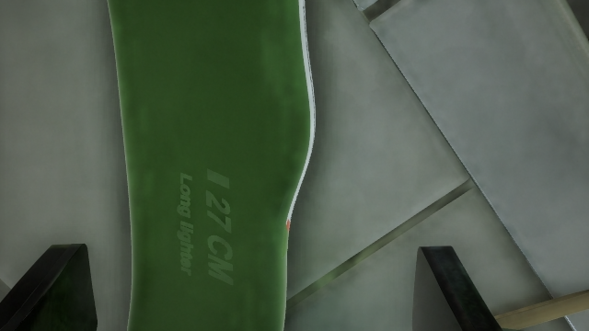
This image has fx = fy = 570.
Teleop check — nudging the hand 3 centimetres forward, would it still be short of the thin wooden stick near (571, 305)? Answer yes or no.
No.
Where do I need to move, side to side and up and down, to be pointing at the spot at (561, 102)?
Right 6.9 centimetres, then up 3.5 centimetres.
how far do I still have to push forward to be even with the spot at (579, 17)
17.1 centimetres.
Sideways, where's the spot at (546, 314) compared to the fingertips?
Right 7.5 centimetres.
